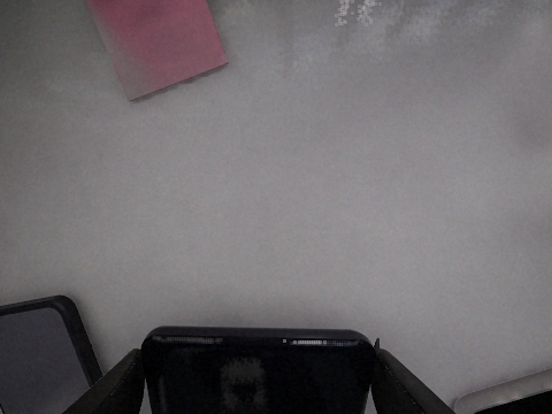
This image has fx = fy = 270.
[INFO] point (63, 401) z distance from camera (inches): 5.0
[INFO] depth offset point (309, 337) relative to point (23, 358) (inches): -1.5
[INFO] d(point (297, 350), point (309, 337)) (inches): 0.2
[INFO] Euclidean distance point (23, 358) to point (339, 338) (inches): 6.1
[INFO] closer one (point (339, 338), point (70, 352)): point (339, 338)
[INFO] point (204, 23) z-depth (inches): 3.8
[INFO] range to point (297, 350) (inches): 3.3
